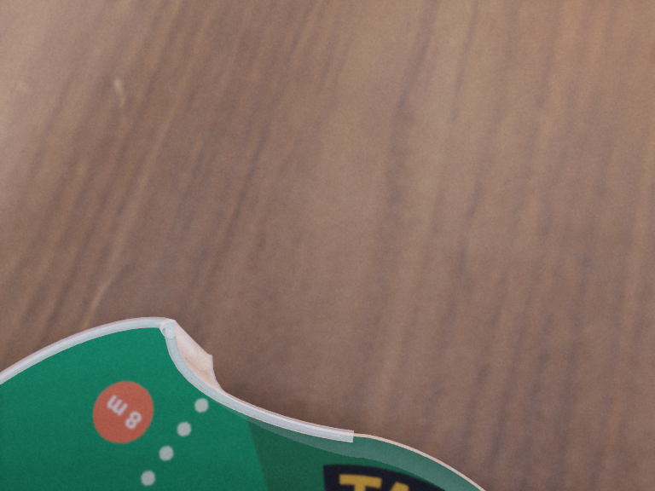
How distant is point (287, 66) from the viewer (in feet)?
0.51

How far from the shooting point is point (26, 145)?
0.15 metres

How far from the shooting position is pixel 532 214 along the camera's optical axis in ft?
0.47

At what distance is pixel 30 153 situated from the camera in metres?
0.15

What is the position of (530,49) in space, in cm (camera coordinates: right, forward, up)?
(4.3, 15.5, 4.2)

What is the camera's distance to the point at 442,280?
141mm

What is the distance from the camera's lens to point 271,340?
138mm

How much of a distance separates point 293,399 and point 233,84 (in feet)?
0.22

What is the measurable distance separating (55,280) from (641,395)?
0.374ft

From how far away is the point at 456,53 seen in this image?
155 mm

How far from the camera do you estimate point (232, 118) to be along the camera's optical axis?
0.15 meters

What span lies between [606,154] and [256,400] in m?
0.09

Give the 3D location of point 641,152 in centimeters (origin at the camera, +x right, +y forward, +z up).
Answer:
(6.4, 14.7, 1.9)

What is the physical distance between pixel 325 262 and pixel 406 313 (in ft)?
0.06

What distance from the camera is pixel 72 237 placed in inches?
5.75

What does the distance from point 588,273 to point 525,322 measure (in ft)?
0.05

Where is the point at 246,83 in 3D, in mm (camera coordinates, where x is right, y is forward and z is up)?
(-17, 155, 35)

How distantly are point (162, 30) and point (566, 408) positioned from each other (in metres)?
0.12

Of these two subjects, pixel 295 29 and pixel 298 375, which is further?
pixel 295 29

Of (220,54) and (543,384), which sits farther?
(220,54)
